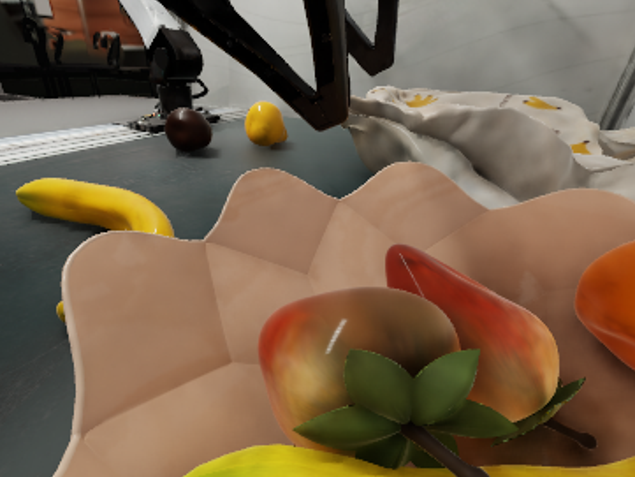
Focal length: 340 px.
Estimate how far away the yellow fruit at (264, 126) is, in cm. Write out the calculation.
True span ≈ 6.7 cm
Opposite edges: (258, 102), (270, 145)
Span in pixels = √((270 - 258)² + (145 - 102)²) = 45 px
Depth = focal length · true span / span in pixels = 340 · 6.7 / 45 = 50.6 cm
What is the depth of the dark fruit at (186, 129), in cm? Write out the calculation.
True span ≈ 6.0 cm
Opposite edges: (168, 139), (207, 119)
Span in pixels = √((207 - 168)² + (139 - 119)²) = 44 px
Depth = focal length · true span / span in pixels = 340 · 6.0 / 44 = 46.4 cm
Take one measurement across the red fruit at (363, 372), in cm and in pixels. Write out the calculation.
True span ≈ 5.6 cm
Opposite edges: (258, 341), (499, 412)
Span in pixels = √((499 - 258)² + (412 - 341)²) = 251 px
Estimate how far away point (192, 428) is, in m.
0.086
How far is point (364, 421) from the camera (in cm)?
6.7
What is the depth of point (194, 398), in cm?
9.5
